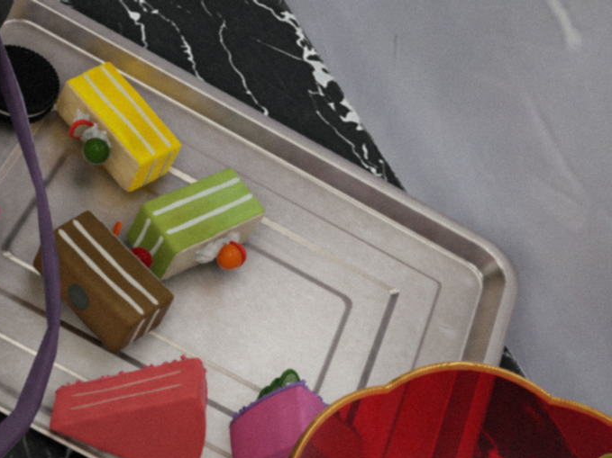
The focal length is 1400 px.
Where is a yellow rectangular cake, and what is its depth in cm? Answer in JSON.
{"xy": [128, 132], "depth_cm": 74.0}
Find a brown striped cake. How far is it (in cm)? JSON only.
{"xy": [126, 313], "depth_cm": 67.2}
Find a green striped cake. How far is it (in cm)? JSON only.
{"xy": [189, 237], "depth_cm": 71.4}
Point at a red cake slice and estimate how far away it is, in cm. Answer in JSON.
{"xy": [170, 429], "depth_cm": 63.4}
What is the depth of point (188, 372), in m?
0.642
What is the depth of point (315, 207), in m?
0.799
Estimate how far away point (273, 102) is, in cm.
84.0
